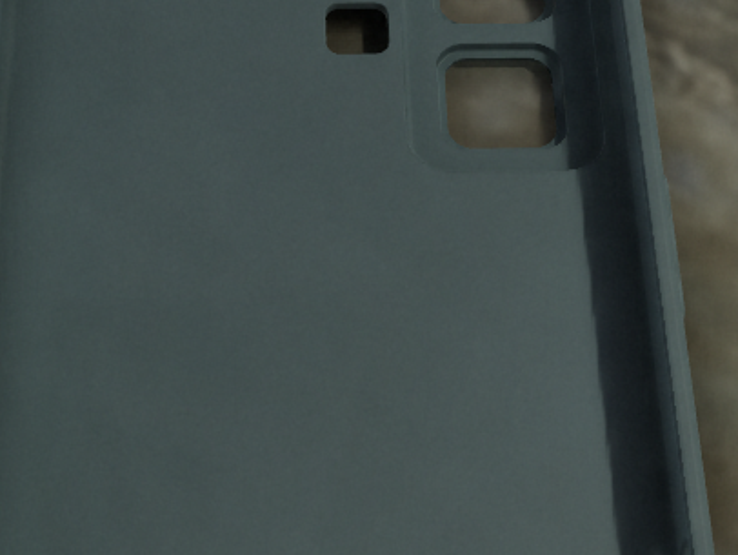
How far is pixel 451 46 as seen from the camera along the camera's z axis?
0.644ft

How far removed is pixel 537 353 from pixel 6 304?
5.6 cm

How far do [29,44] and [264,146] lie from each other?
3.0 centimetres

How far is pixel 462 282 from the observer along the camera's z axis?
18.0cm

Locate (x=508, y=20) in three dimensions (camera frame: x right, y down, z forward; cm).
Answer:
(1.7, -3.1, 20.2)

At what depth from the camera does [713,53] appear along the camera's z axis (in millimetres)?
201

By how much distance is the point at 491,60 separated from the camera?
0.20 meters

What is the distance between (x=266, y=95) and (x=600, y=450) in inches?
2.18

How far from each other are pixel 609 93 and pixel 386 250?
0.03 m

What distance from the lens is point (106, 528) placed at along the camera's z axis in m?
0.17

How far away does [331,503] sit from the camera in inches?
6.58

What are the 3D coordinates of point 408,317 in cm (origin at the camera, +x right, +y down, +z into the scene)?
(0.4, 0.4, 17.7)

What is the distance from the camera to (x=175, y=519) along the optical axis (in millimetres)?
166

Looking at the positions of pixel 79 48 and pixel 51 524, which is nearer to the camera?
pixel 51 524

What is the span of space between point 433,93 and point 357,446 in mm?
45

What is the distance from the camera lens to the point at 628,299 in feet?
0.59

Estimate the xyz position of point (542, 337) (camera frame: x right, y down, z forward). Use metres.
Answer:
(0.018, 0.006, 0.177)

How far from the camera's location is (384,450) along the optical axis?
0.17 meters
